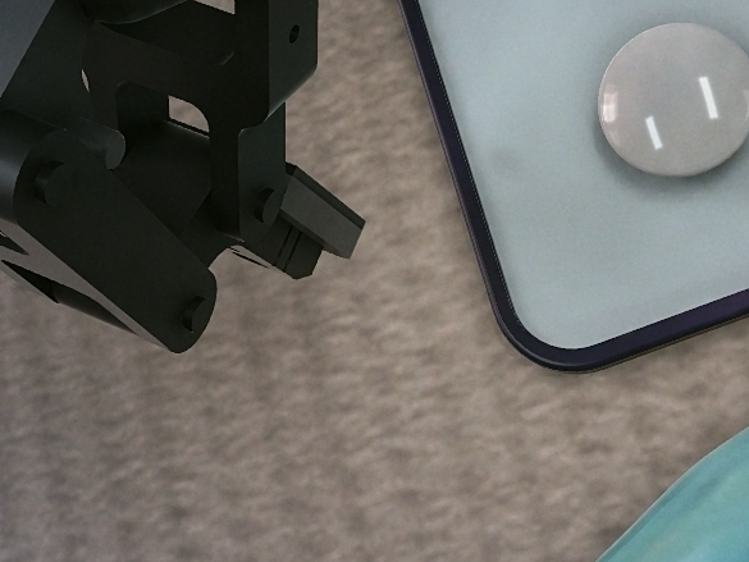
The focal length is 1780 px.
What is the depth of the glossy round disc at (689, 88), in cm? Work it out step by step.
Actual size ≈ 2.9 cm
Opposite edges: (621, 157), (736, 42)
Apparent size = √((736 − 621)² + (157 − 42)²) = 163 px
Depth = focal length × actual size ÷ apparent size = 1780 × 2.9 ÷ 163 = 31.7 cm
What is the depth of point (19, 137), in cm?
19.3
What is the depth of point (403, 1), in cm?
34.9
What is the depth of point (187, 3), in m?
0.241
